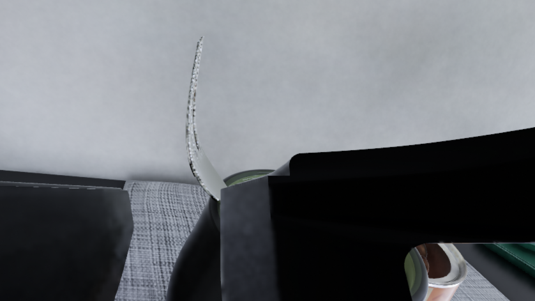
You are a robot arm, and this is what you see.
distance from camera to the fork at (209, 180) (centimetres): 14.8
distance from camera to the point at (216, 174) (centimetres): 15.8
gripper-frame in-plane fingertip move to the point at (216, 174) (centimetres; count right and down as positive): [0.8, 4.1]
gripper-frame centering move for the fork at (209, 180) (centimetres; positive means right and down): [0.6, 3.7]
